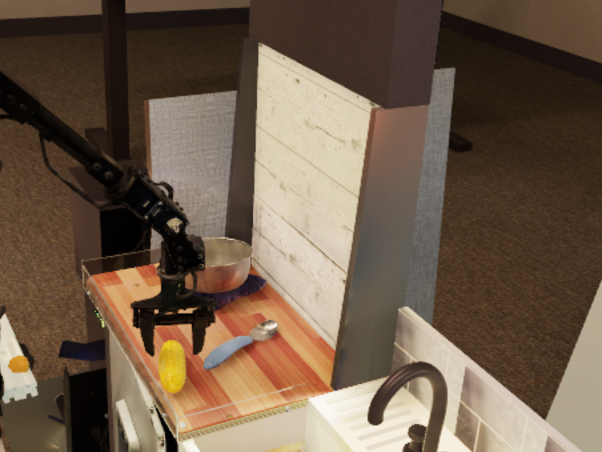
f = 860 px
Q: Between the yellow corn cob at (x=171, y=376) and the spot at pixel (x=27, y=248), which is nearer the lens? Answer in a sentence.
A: Of the two, the spot at pixel (x=27, y=248) and the yellow corn cob at (x=171, y=376), the one nearest the camera is the yellow corn cob at (x=171, y=376).
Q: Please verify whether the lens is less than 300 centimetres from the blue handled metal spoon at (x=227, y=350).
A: Yes.
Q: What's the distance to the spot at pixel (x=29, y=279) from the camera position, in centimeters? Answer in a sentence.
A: Relative to the camera, the spot at pixel (x=29, y=279) sits at a depth of 229.5 centimetres.
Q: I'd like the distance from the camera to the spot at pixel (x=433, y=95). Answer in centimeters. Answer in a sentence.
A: Judging by eye, the spot at pixel (x=433, y=95) is 150.5 centimetres from the camera.
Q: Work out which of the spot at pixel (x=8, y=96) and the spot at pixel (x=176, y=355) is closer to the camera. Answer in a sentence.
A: Between the spot at pixel (x=8, y=96) and the spot at pixel (x=176, y=355), the lens is nearest to the spot at pixel (x=8, y=96).
